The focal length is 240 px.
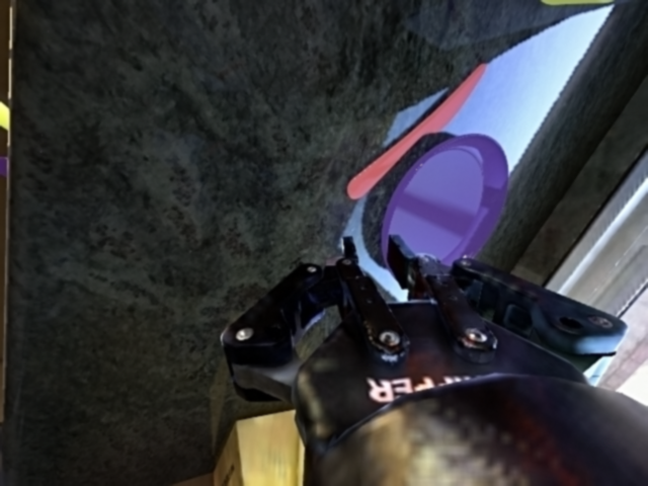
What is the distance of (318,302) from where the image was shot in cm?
12.2

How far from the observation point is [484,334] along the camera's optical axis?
0.233 feet

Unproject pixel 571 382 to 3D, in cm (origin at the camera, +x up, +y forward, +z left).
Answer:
(-2.1, 3.7, -3.8)

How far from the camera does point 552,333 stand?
0.080 m

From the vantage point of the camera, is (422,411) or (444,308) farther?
(444,308)

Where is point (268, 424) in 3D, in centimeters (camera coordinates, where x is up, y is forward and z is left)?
(-23.0, 30.2, 7.0)

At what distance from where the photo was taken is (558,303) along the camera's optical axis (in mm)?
88

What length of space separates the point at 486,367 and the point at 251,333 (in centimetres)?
7.2

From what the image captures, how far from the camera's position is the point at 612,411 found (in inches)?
1.30

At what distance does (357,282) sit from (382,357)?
0.116 feet

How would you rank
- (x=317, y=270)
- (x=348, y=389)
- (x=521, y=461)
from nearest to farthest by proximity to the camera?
(x=521, y=461)
(x=348, y=389)
(x=317, y=270)

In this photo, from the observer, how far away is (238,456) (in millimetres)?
265

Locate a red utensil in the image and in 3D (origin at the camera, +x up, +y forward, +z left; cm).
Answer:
[458,99], at (13.6, 22.6, -12.7)

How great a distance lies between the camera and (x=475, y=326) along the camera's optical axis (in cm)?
7.4

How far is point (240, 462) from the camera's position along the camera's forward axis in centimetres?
25.7

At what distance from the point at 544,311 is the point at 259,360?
10.1 cm

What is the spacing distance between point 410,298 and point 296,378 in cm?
8.3

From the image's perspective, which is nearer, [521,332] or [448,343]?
[448,343]
